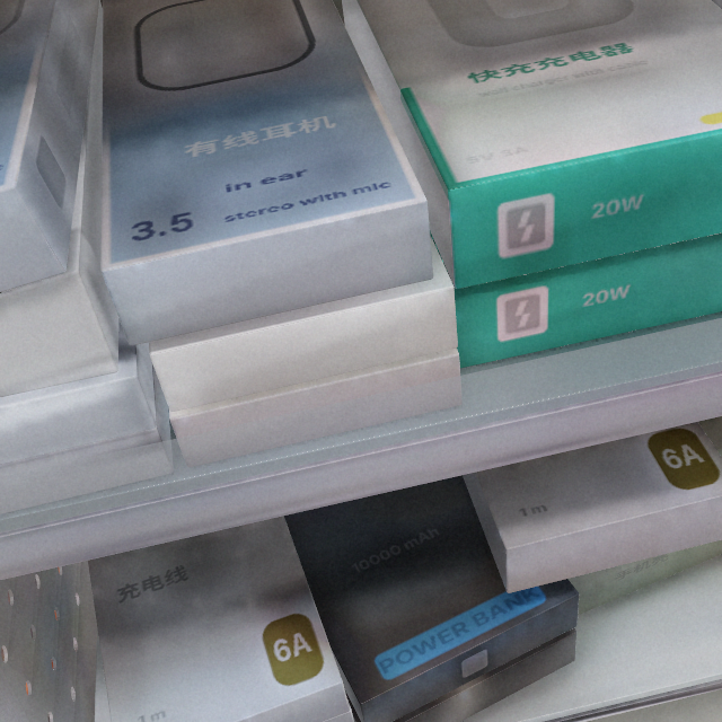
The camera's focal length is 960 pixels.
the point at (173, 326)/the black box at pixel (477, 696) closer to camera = point at (173, 326)
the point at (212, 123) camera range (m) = 0.266
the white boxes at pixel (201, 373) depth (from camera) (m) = 0.241
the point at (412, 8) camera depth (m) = 0.311
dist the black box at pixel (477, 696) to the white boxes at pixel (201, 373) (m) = 0.234
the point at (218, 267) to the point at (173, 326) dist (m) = 0.020
